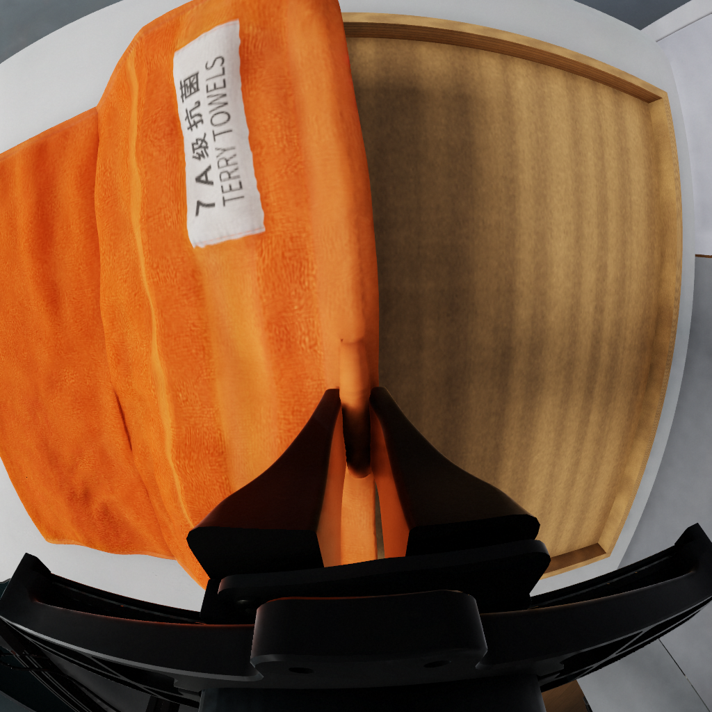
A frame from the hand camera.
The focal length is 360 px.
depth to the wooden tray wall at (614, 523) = 9.9 inches
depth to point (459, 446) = 8.9 inches
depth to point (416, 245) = 7.6 inches
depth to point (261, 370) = 5.2 inches
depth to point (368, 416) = 4.3 inches
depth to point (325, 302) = 4.6 inches
